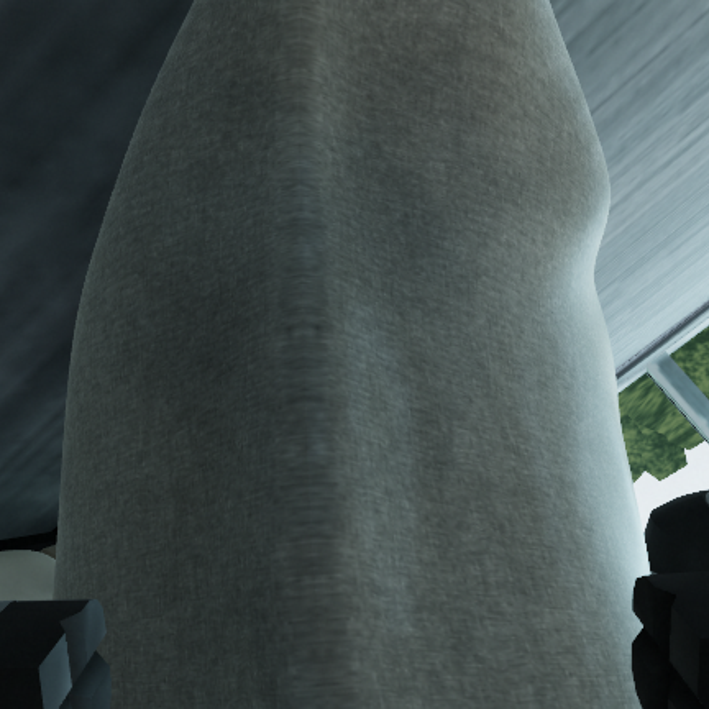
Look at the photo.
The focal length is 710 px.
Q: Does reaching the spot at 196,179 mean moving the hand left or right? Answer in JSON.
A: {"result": "left"}
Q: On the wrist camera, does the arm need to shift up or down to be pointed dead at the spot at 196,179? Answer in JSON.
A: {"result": "up"}
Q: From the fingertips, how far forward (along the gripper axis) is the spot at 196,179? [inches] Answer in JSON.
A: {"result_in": 3.4}
